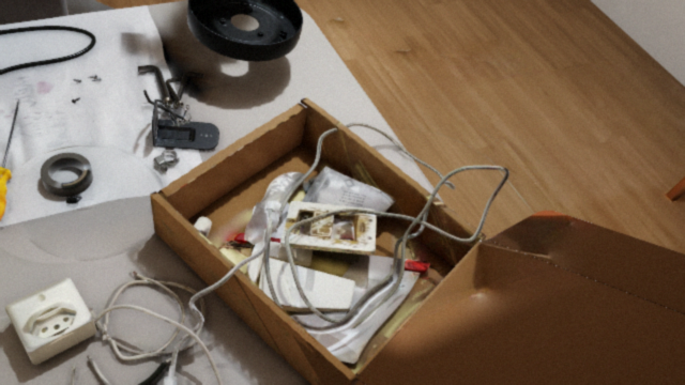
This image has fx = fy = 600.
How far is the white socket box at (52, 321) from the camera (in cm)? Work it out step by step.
Physical span ~ 6.1 cm
Edge pixels: (37, 289), (66, 348)
Apparent span = sqrt((66 - 37)**2 + (348 - 289)**2) = 66 px
Distance = focal length * physical span / apparent span = 600 * 6.1 / 66 = 55.5 cm
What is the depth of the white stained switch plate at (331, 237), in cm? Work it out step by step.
Physical span ~ 4.9 cm
Edge pixels: (331, 258), (333, 214)
Apparent span = sqrt((333 - 331)**2 + (258 - 214)**2) = 44 px
Distance = focal length * physical span / apparent span = 600 * 4.9 / 44 = 66.8 cm
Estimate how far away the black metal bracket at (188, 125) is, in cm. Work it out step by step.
Physical span ~ 8.3 cm
Edge pixels: (152, 123), (217, 127)
Apparent span = sqrt((217 - 152)**2 + (127 - 123)**2) = 65 px
Distance = focal length * physical span / apparent span = 600 * 8.3 / 65 = 76.6 cm
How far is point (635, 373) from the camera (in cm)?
49.3
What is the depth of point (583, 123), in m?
2.08
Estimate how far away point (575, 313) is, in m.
0.55
